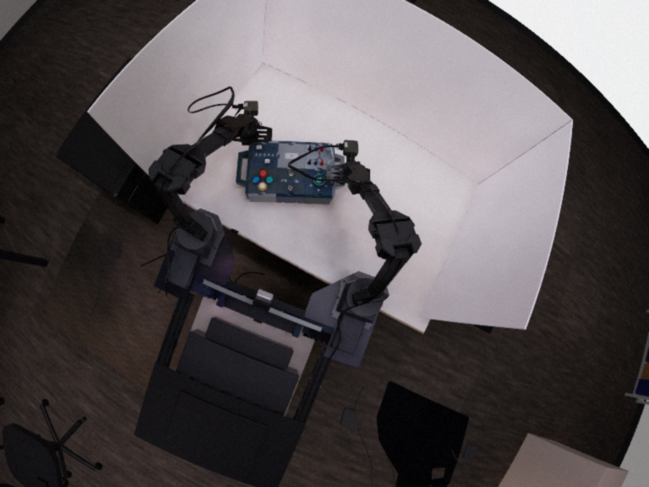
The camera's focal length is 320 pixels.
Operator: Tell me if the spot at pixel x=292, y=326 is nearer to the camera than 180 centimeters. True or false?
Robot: True
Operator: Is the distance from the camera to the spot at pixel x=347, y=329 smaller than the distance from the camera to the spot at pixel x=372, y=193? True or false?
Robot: False
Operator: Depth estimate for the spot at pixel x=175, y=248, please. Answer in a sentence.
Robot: I'd say 101.6 centimeters.
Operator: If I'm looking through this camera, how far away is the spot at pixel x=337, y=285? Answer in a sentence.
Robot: It's 107.7 centimeters away.
